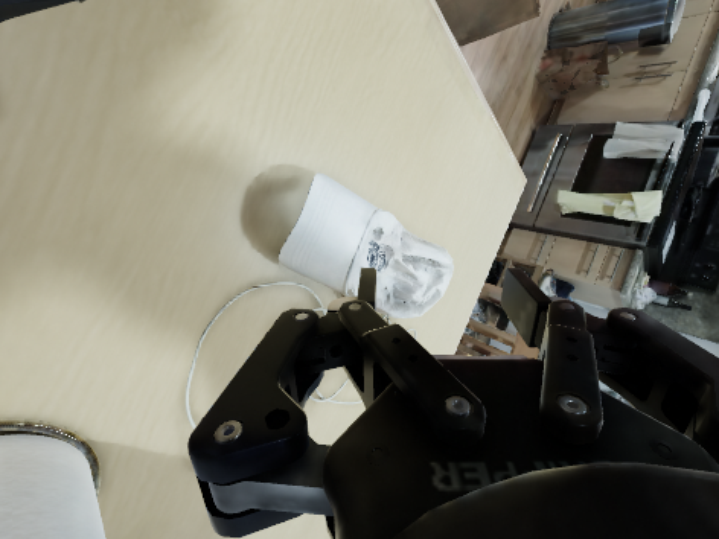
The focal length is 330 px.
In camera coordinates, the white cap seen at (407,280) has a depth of 17.7 inches.
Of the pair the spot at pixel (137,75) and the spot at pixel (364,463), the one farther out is the spot at pixel (137,75).
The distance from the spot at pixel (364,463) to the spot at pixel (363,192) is 14.7 inches.
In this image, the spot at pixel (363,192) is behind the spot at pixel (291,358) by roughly 12.4 inches.
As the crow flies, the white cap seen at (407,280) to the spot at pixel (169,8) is 13.9 inches.
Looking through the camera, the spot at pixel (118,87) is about 9.7 inches away.
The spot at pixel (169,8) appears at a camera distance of 9.9 inches.
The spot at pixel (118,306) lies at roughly 11.1 inches from the camera.
